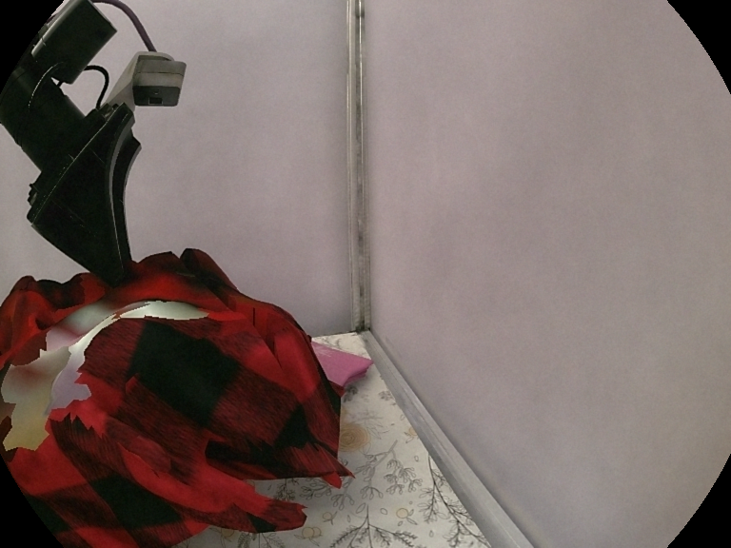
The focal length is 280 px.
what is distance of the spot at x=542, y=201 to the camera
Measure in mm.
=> 133
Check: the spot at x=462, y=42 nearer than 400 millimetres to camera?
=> Yes
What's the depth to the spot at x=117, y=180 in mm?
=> 170
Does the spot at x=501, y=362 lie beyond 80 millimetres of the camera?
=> Yes
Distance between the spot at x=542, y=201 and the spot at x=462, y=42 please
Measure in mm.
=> 151
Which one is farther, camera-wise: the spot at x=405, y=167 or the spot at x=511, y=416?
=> spot at x=405, y=167
